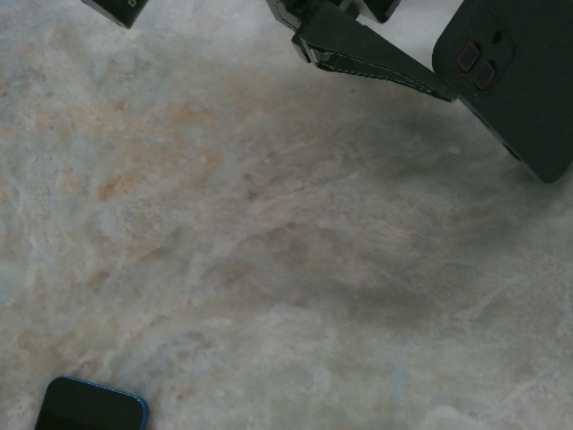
So which is further, the point at x=485, y=270 or the point at x=16, y=41?
A) the point at x=485, y=270
B) the point at x=16, y=41

B) the point at x=16, y=41

how far the point at x=25, y=147 from the point at x=376, y=124
A) 5.7 inches
B) 10.0 inches

B) 10.0 inches

I'd like to know the distance between the point at x=16, y=41 and the point at x=96, y=224.
A) 6.4 inches
B) 12.3 inches
C) 3.3 inches

A) 6.4 inches

